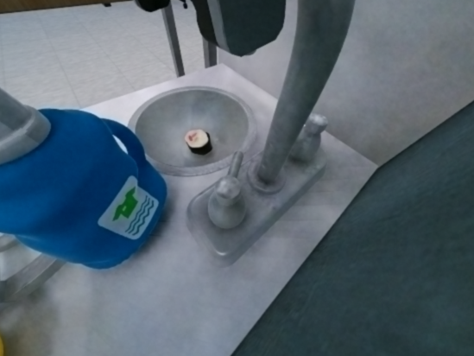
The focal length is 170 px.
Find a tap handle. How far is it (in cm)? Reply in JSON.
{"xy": [223, 200], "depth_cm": 9.5}
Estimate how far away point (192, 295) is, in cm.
11.3
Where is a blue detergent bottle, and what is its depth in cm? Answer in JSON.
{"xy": [48, 193], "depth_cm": 5.9}
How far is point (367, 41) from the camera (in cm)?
14.4
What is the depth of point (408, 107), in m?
0.14
